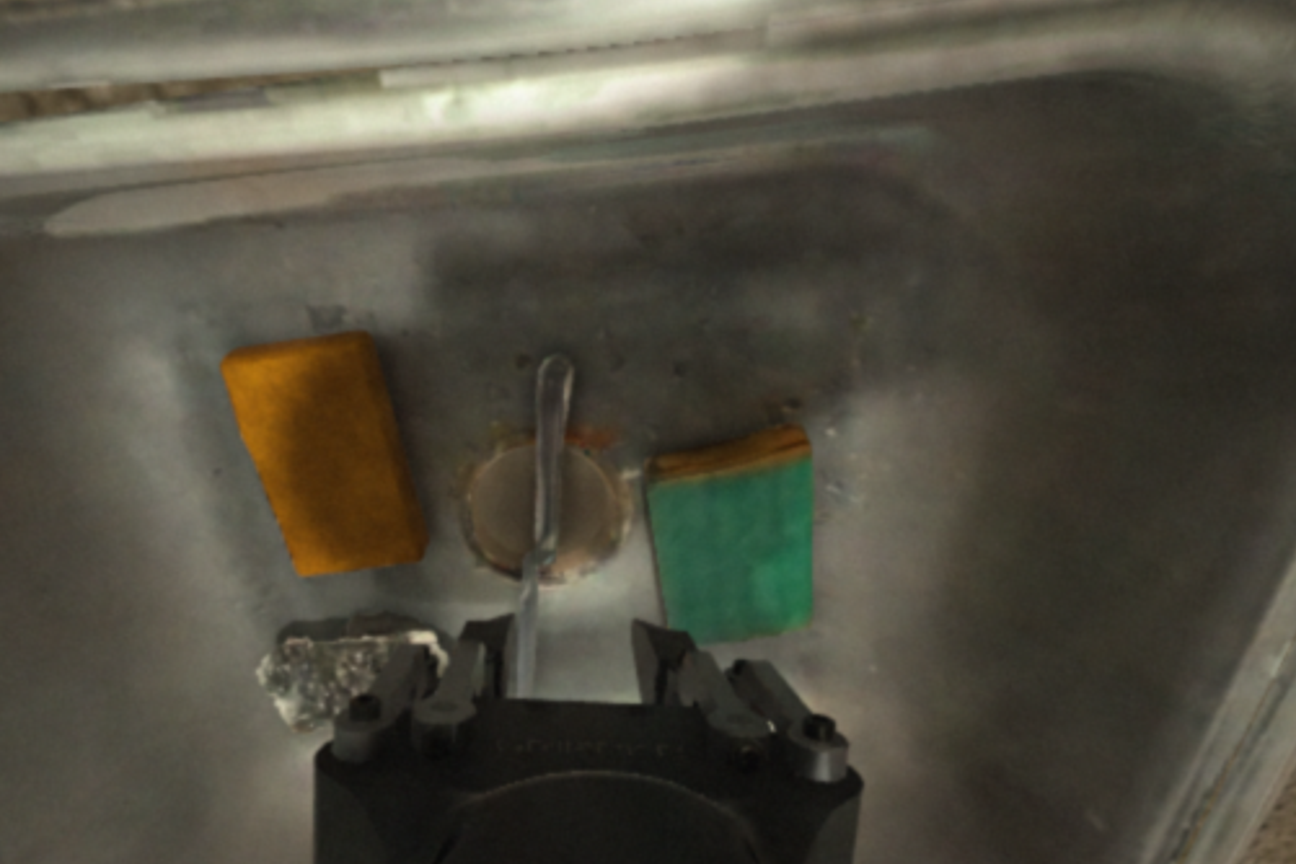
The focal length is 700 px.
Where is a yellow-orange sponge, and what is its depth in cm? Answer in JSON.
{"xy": [303, 441], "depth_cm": 30.0}
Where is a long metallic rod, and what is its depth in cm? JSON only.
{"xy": [552, 410], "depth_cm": 30.3}
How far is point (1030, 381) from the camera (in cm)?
24.3
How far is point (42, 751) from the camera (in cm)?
26.3
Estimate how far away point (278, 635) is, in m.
0.374
